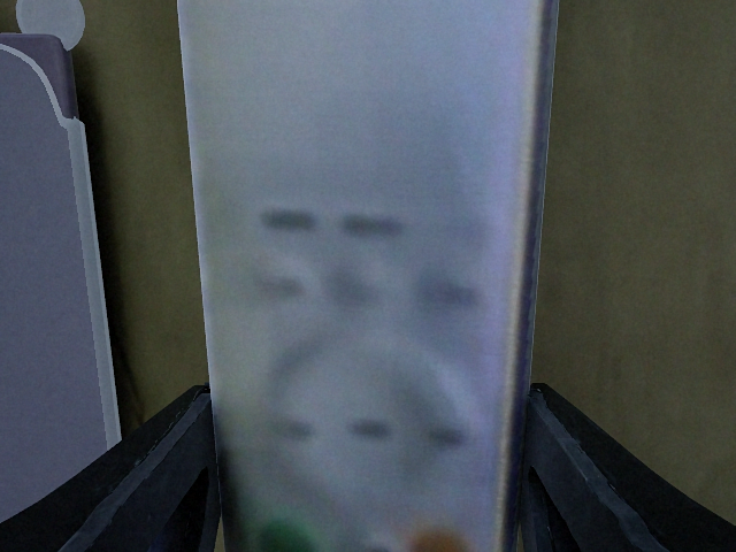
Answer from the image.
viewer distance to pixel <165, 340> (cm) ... 17
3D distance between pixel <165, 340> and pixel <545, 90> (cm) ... 14
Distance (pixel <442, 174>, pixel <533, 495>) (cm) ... 5
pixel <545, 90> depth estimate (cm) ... 8
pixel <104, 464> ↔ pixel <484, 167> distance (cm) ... 6
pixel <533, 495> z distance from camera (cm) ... 9
